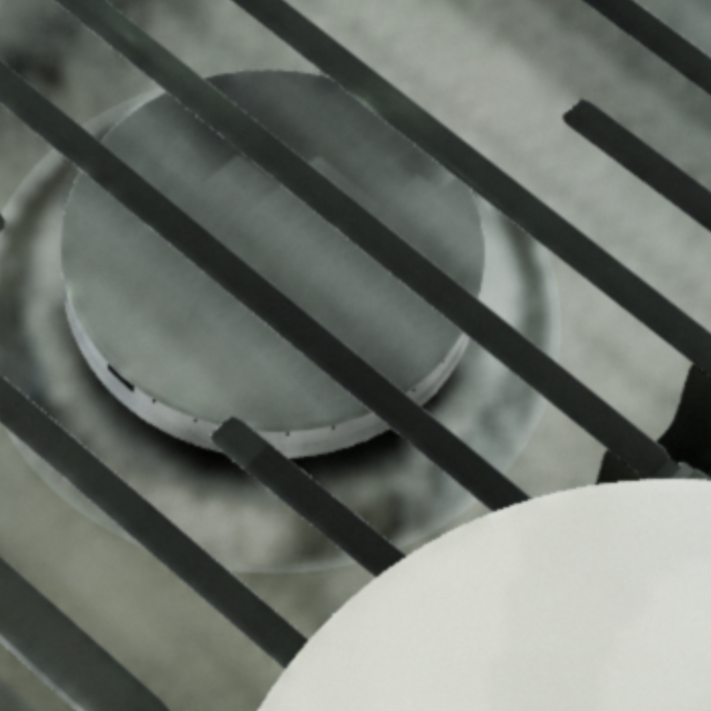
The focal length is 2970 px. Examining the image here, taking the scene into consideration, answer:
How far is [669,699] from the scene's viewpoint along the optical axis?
0.595 meters

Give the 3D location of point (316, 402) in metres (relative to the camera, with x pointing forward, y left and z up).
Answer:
(0.799, 0.010, -0.013)

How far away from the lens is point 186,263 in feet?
2.684

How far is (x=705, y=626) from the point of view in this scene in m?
0.603

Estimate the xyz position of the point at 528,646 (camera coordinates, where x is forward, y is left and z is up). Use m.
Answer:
(0.598, -0.035, -0.059)

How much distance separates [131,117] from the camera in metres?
0.843

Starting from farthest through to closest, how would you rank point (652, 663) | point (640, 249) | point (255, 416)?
point (640, 249) → point (255, 416) → point (652, 663)

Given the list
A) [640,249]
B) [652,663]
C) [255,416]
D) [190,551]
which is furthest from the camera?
[640,249]

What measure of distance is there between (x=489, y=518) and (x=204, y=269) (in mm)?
198

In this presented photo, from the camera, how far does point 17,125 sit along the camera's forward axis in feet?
2.904

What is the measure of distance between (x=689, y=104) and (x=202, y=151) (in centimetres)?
16.0

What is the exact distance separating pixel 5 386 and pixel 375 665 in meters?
0.203

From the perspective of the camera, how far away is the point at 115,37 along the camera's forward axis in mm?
824

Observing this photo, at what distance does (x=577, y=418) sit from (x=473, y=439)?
65 mm

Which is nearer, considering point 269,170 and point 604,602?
point 604,602

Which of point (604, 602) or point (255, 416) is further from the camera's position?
point (255, 416)

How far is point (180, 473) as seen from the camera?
81.7 cm

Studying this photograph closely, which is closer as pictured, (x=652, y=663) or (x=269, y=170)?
(x=652, y=663)

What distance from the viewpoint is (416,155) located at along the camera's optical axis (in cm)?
84.2

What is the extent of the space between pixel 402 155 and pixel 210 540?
122mm

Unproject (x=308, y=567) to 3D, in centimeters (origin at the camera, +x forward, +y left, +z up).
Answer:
(81.6, 1.3, -5.8)

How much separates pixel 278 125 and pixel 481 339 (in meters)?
0.103

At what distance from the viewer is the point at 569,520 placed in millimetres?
612
